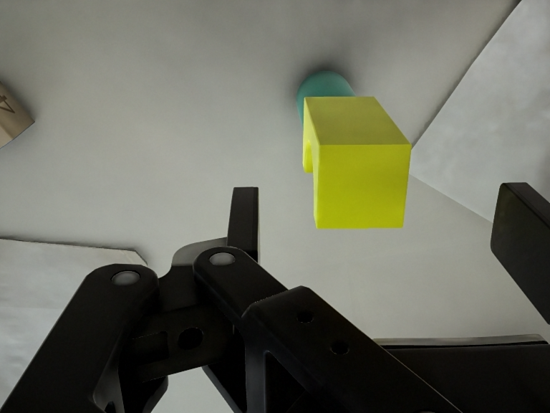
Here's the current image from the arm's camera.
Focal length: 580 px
Q1. Camera-to-yellow block @ [372, 184] range (mm)?
A1. 183 mm

Q2. Which is at a greater distance from the camera, the point at [237, 202] or the point at [342, 189]?
A2. The point at [342, 189]

Q3. Hey, which is nearer the camera, the point at [208, 371] or the point at [54, 386]?
A3. The point at [54, 386]

Q4. What's the depth of the point at [156, 337] in this frame (mm)?
A4. 113 mm

Q5. Looking at this photo, what's the depth of the point at [427, 0] (mm)?
A5. 275 mm

Q6. Depth to the point at [377, 209], please. [mm]
A6. 187 mm

Q7. I'd like to know the distance between the point at [427, 0] and the point at [54, 386]. [mm]
A7. 251 mm

Q8. I want to know how far the point at [156, 337] is from the yellow block @ [372, 184]. [mm]
A8. 95 mm

